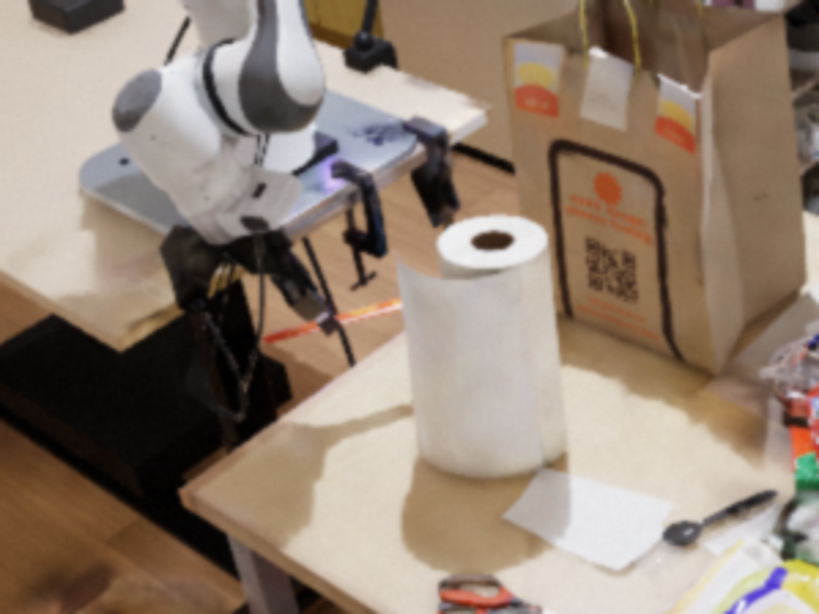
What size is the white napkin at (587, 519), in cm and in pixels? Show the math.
Physical size ≈ 16.8 cm
Endpoints: (518, 501), (658, 539)
Size in the image = √((658 − 518)² + (539 − 501)²) = 145 px
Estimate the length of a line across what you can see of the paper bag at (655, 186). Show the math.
Physical size ≈ 34.7 cm
Endpoints: (517, 201), (799, 172)
Size in the image = √((799 − 517)² + (201 − 172)²) = 283 px
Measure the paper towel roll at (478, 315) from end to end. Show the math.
Physical size ≈ 29.7 cm
Endpoints: (469, 219), (494, 476)
Size in the image = √((494 − 469)² + (476 − 219)²) = 258 px
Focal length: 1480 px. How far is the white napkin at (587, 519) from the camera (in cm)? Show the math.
Depth = focal length × physical size / size in the image = 1480 × 16.8 / 145 = 171.5 cm
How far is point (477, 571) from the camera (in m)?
1.587
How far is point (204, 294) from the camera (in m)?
1.562
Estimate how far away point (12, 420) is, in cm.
288.8
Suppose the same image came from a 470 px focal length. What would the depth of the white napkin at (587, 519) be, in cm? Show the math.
Depth = focal length × physical size / size in the image = 470 × 16.8 / 145 = 54.5 cm
